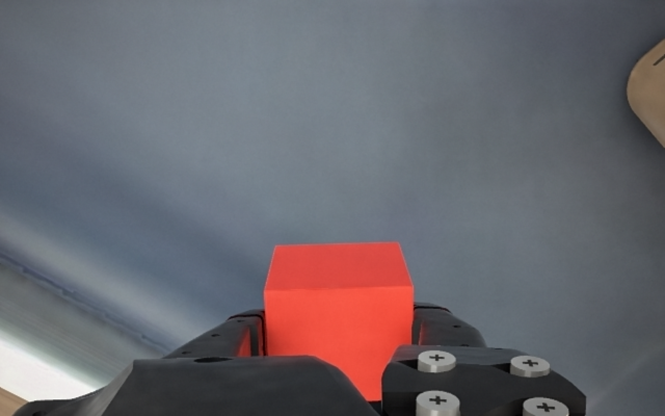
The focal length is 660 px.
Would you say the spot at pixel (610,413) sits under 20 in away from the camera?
yes
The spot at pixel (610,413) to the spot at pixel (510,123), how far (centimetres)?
13.3 cm
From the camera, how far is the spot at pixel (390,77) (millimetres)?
215 mm
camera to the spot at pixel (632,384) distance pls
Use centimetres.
26.3 cm
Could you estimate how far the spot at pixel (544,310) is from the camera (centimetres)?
25.0 cm
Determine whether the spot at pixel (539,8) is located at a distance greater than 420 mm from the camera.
no
